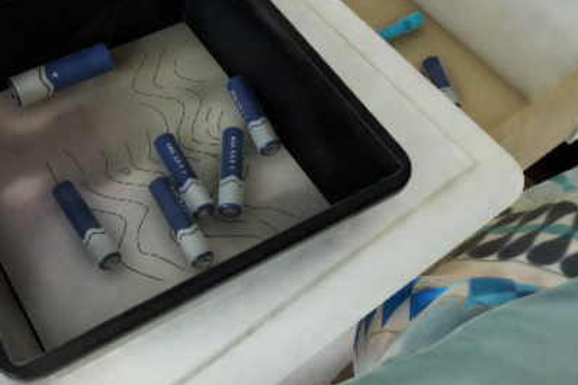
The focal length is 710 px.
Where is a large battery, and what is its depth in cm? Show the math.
Pixel: (55, 74)
Endpoints: (10, 94), (110, 54)
Span in the image = √((110 - 10)² + (94 - 54)²) = 108 px
Real span ≈ 5.0 cm
Distance = focal length × real span / span in the image = 710 × 5.0 / 108 = 32.9 cm
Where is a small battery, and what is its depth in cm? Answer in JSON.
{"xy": [174, 163], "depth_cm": 31.0}
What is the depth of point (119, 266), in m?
0.29
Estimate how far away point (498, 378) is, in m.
0.24
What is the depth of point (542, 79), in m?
0.54
